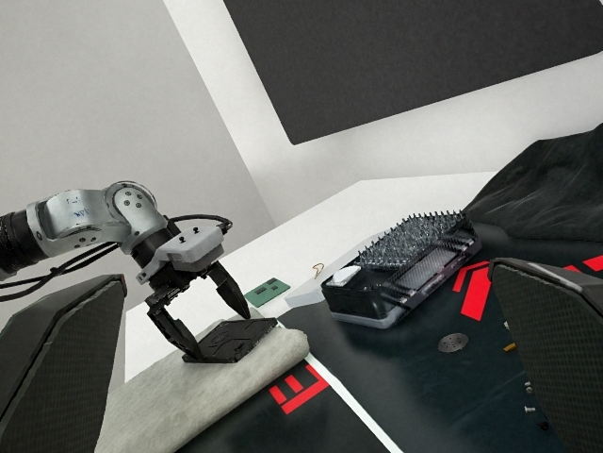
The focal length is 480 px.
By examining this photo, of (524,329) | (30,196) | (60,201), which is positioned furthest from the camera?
(30,196)

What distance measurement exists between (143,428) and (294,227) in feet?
1.93

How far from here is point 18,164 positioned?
5.620 ft

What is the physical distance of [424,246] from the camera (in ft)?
1.51

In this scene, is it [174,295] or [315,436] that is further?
[174,295]

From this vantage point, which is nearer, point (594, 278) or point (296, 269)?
point (594, 278)

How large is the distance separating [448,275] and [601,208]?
14.7cm

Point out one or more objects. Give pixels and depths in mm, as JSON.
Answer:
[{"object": "silver platter clamp cap", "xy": [441, 343], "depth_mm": 363}, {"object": "black box", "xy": [459, 243], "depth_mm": 472}, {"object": "green circuit board", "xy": [277, 287], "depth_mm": 661}, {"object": "black hard drive", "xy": [216, 346], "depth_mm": 523}]

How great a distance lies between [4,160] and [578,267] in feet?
6.09

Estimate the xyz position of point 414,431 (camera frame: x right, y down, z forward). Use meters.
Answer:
(0.069, 0.126, 0.294)

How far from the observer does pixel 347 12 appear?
2.746 feet

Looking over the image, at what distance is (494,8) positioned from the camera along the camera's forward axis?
0.57 metres

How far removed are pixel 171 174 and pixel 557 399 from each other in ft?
6.27

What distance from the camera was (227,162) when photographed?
1971 mm

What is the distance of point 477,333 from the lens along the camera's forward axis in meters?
0.36

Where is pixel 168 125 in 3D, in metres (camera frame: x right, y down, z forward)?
(-0.526, -0.400, 1.882)

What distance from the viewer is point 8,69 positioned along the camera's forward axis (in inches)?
66.32

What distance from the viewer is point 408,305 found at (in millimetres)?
432
